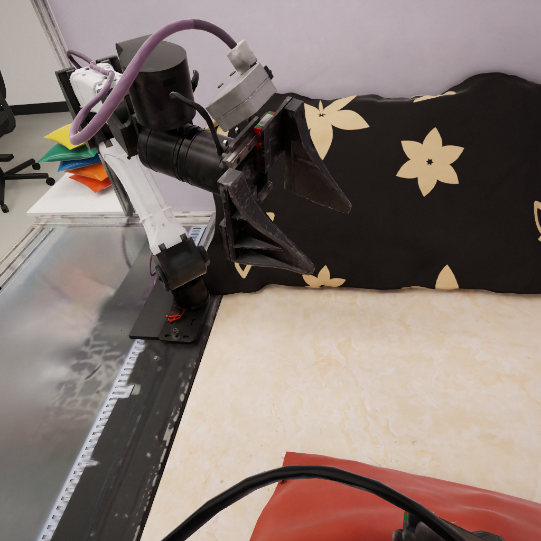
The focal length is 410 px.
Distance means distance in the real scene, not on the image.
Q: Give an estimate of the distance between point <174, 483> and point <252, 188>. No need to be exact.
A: Approximately 42 cm.
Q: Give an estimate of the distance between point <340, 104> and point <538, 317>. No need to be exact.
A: Approximately 50 cm.
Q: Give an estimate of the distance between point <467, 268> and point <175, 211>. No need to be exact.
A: Approximately 70 cm.
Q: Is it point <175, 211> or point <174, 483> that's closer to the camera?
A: It's point <174, 483>.
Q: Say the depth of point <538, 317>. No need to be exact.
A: 67 cm.
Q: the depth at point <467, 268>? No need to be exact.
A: 71 cm.
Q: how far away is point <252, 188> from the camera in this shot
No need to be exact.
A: Close to 39 cm.
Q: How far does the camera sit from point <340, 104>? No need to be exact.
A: Estimated at 73 cm.
